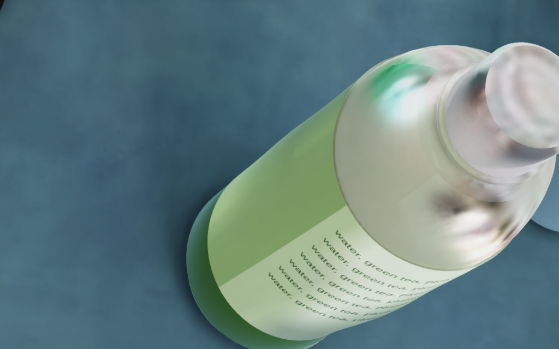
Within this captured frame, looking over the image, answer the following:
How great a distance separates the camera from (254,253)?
2.066 feet

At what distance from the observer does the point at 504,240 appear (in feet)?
1.839

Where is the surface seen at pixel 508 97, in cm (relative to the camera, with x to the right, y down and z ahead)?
(5.6, -1.9, 51.8)

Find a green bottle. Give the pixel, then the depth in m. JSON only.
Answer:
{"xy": [386, 175], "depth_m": 0.546}

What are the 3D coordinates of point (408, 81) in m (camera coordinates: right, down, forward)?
(0.033, -0.024, 0.546)

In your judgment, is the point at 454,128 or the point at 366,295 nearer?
the point at 454,128

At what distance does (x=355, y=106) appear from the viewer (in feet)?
1.844

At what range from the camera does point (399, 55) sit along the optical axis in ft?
1.869

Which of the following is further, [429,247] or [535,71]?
[429,247]

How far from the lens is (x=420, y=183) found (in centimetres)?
54.0

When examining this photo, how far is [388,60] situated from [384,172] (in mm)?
48

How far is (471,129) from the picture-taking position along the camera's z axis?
1.713 feet

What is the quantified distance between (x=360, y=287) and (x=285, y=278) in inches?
1.27

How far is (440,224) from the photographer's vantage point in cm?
54.6

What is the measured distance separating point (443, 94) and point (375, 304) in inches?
3.78

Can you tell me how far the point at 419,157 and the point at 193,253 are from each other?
0.158 metres

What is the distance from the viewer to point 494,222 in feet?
1.792

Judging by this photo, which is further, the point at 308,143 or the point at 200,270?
the point at 200,270
